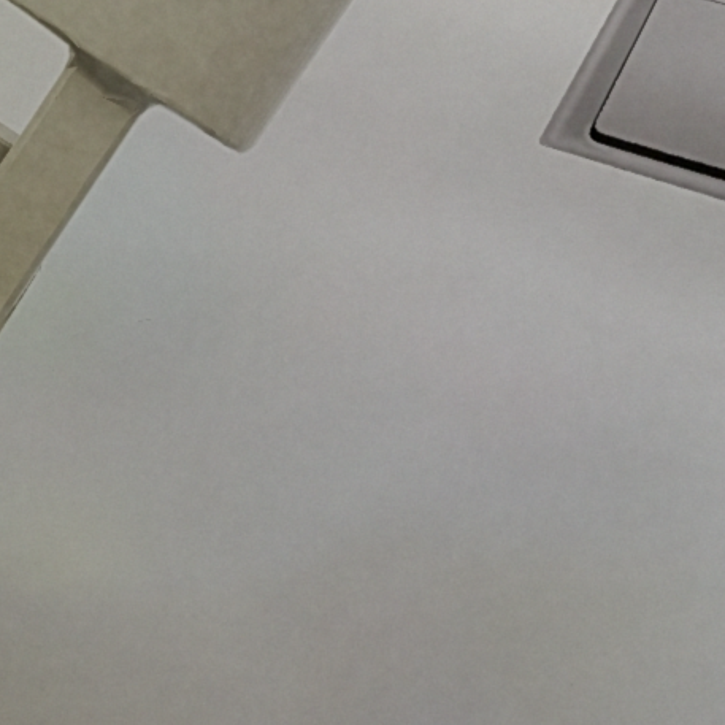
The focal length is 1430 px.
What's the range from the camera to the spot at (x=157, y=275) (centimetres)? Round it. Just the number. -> 69
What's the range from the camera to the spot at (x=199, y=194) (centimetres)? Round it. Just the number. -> 72
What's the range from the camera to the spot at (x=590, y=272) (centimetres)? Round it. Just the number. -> 67
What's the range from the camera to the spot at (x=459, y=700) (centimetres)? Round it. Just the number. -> 57
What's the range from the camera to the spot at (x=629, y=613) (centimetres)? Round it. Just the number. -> 58
